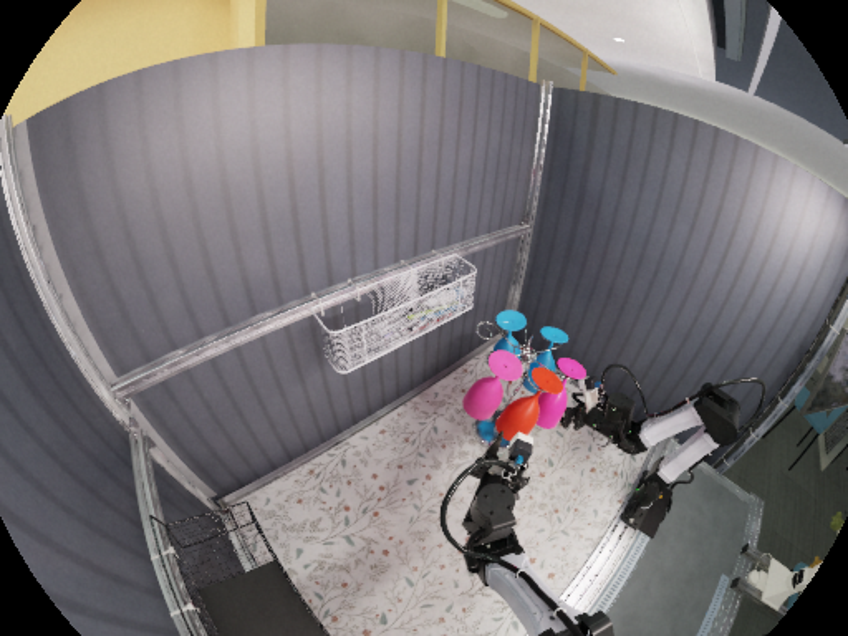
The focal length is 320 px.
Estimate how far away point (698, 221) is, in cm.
59.8
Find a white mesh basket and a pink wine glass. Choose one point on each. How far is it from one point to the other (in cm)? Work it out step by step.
White mesh basket: pixel (393, 345), depth ~ 66.2 cm
Pink wine glass: pixel (487, 396), depth ~ 66.9 cm
Difference across the image ~ 23.0 cm
Depth difference = 66.9 - 66.2 = 0.7 cm
Straight-line distance = sqrt(difference across the image**2 + depth difference**2) = sqrt(23.0**2 + 0.7**2) = 23.0 cm
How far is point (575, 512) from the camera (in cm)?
67.7
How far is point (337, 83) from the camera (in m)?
0.42
